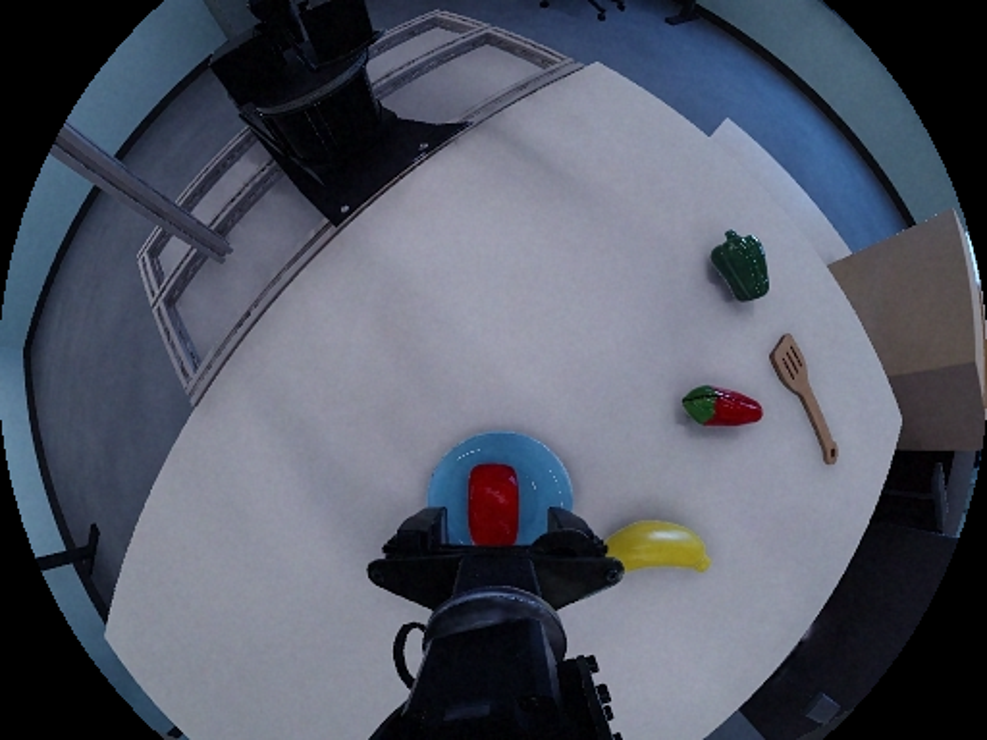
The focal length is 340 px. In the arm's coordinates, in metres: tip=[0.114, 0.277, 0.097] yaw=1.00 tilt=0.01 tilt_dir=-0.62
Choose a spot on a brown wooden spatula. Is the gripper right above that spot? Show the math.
Brown wooden spatula: pixel (793, 372)
Spot straight below the gripper: (495, 523)
Offset right in the image: about 0.261 m
Offset up in the image: about 0.090 m
Image right, in the arm's axes = (cos(yaw), sin(yaw)) = (cos(1.00), sin(1.00)) = (0.540, 0.841)
Image up, in the arm's axes = (-sin(yaw), cos(yaw)) = (-0.841, 0.540)
Move = offset right * image right + offset up * image up = 0.261 * (0.540, 0.841) + 0.090 * (-0.841, 0.540) = (0.065, 0.268) m
Target = tip + move = (0.114, 0.277) + (0.065, 0.268) = (0.179, 0.545) m
Distance to move = sqrt(0.065^2 + 0.268^2) = 0.276 m
Lined up (within 0.02 m)? 0.276 >= 0.02, so no
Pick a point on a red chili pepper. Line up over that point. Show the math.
Red chili pepper: pixel (721, 409)
Spot straight below the gripper: (495, 523)
Offset right in the image: about 0.152 m
Offset up in the image: about 0.063 m
Image right, in the arm's axes = (cos(yaw), sin(yaw)) = (cos(1.00), sin(1.00)) = (0.540, 0.841)
Image up, in the arm's axes = (-sin(yaw), cos(yaw)) = (-0.841, 0.540)
Move = offset right * image right + offset up * image up = 0.152 * (0.540, 0.841) + 0.063 * (-0.841, 0.540) = (0.029, 0.162) m
Target = tip + move = (0.114, 0.277) + (0.029, 0.162) = (0.143, 0.439) m
Distance to move = sqrt(0.029^2 + 0.162^2) = 0.165 m
Already lined up (within 0.02 m)? 0.165 >= 0.02, so no
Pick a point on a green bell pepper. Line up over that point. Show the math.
Green bell pepper: pixel (739, 276)
Spot straight below the gripper: (495, 523)
Offset right in the image: about 0.186 m
Offset up in the image: about 0.161 m
Image right, in the arm's axes = (cos(yaw), sin(yaw)) = (cos(1.00), sin(1.00)) = (0.540, 0.841)
Image up, in the arm's axes = (-sin(yaw), cos(yaw)) = (-0.841, 0.540)
Move = offset right * image right + offset up * image up = 0.186 * (0.540, 0.841) + 0.161 * (-0.841, 0.540) = (-0.035, 0.243) m
Target = tip + move = (0.114, 0.277) + (-0.035, 0.243) = (0.079, 0.520) m
Distance to move = sqrt((-0.035)^2 + 0.243^2) = 0.246 m
Already lined up (within 0.02 m)? 0.246 >= 0.02, so no
